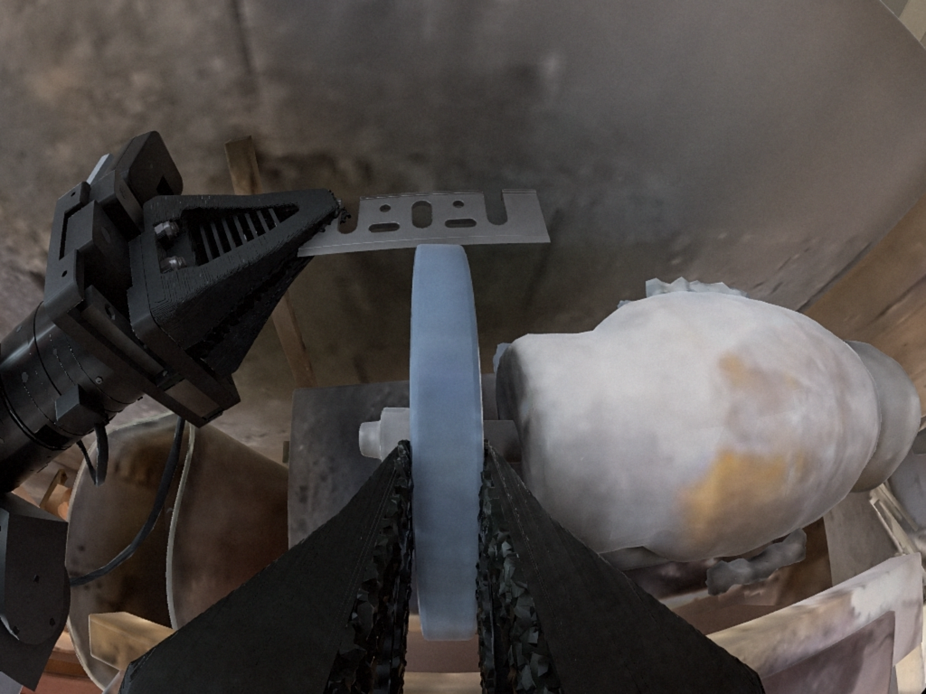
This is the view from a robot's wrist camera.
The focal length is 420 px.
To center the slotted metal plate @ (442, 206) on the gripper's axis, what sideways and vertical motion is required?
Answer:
2 mm to the left and 43 mm up.
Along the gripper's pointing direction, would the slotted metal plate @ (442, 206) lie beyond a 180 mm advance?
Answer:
No.
